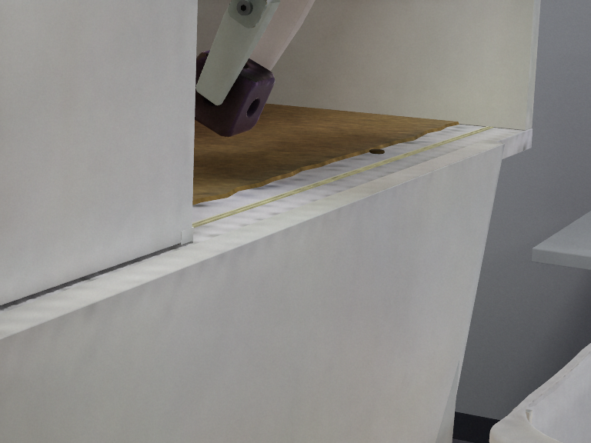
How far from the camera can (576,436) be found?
3.250 ft

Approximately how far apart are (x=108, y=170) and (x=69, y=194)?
0.089 ft

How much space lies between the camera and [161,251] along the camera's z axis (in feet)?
2.12

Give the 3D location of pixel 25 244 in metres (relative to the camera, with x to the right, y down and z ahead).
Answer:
(-0.095, 0.008, 0.553)

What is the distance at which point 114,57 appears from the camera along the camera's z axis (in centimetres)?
59.2

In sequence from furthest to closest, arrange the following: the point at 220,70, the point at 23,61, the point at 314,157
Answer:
the point at 314,157
the point at 220,70
the point at 23,61

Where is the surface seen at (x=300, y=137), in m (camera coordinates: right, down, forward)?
(0.003, -0.053, 0.989)

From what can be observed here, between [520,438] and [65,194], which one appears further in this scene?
[520,438]

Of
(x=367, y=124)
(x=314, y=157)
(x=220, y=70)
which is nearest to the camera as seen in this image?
(x=220, y=70)

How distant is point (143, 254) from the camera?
0.63 m

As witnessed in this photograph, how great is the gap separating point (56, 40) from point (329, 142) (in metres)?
0.43

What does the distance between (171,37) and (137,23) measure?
28mm

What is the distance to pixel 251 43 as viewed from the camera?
805 mm

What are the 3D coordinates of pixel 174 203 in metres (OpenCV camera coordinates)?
(-0.050, -0.008, 0.649)

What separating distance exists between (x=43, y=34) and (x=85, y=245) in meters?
0.09

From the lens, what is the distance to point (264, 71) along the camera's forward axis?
2.779ft

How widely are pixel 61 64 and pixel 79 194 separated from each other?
0.05 m

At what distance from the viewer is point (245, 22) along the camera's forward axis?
799 mm

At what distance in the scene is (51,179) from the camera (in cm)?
56.3

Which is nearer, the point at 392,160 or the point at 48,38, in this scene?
the point at 48,38

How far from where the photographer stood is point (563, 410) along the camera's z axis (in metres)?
0.97

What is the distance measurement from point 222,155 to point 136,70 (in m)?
0.29

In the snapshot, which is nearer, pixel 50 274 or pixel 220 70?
pixel 50 274
